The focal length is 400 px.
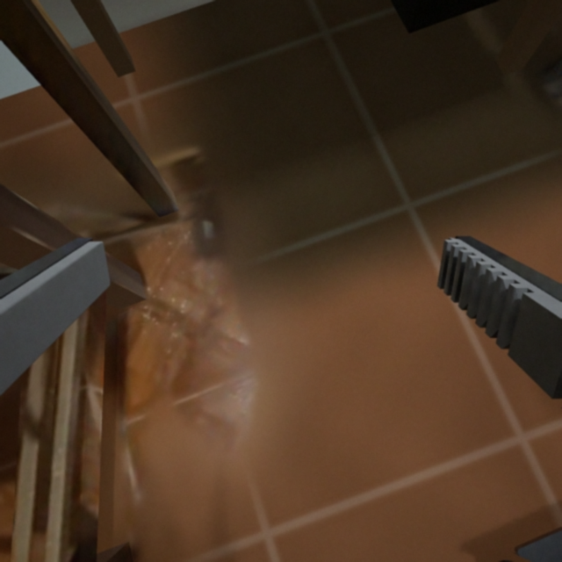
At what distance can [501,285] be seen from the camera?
0.072 m

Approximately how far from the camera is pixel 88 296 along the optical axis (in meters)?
0.087

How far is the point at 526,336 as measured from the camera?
0.213 feet

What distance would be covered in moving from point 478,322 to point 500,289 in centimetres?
1.0

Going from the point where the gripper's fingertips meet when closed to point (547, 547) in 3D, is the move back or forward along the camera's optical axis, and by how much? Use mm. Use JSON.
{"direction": "forward", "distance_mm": 396}

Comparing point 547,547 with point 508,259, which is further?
point 547,547

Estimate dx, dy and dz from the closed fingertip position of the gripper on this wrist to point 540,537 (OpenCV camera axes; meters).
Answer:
(0.328, 0.328, 0.402)

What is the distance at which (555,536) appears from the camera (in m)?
0.497

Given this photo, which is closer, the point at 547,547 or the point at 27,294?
the point at 27,294

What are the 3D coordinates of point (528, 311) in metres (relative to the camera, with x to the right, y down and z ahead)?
(0.040, 0.005, 0.064)

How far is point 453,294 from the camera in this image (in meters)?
0.091

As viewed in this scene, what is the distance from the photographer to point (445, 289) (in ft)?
0.311

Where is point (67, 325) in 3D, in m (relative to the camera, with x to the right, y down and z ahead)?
(-0.042, 0.009, 0.078)

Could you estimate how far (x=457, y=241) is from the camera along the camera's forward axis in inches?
3.69

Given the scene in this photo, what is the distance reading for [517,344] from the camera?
0.220 ft

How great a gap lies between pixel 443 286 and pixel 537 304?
1.41 inches

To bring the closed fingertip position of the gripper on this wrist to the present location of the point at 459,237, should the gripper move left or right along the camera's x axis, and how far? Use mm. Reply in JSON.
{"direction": "right", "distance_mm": 45}

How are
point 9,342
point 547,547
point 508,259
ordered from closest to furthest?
1. point 9,342
2. point 508,259
3. point 547,547

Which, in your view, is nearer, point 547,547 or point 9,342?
point 9,342

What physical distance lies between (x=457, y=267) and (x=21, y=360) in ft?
0.284

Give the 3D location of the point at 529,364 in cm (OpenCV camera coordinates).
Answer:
(4.0, 1.4, 6.4)

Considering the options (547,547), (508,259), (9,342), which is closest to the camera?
(9,342)

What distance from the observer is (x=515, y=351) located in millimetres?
68

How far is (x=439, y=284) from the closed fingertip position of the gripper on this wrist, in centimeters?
4.1

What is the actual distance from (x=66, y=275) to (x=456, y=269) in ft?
0.270
